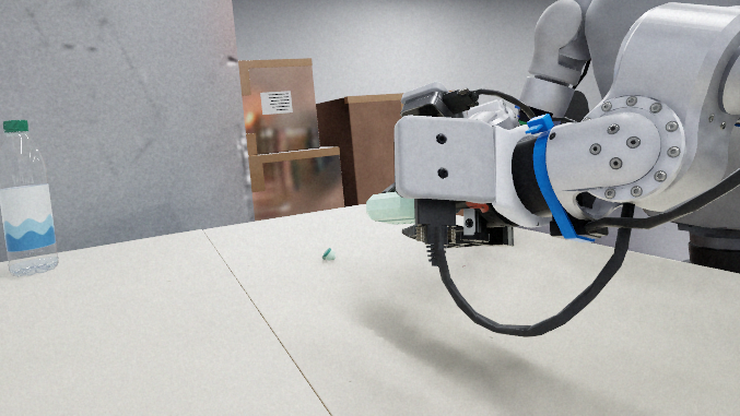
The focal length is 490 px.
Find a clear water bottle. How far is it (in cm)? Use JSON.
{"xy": [15, 168], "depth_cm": 68.8}
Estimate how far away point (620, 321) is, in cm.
36.5
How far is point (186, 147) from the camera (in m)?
1.126
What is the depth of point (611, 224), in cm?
24.8
